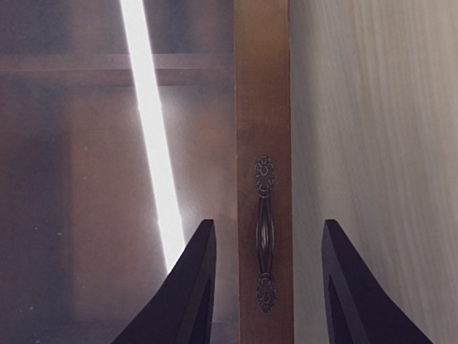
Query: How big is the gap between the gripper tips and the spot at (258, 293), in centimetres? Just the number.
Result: 4.6
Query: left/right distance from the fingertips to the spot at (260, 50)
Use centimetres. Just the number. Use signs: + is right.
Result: -0.3
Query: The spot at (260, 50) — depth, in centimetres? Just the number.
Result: 15.7
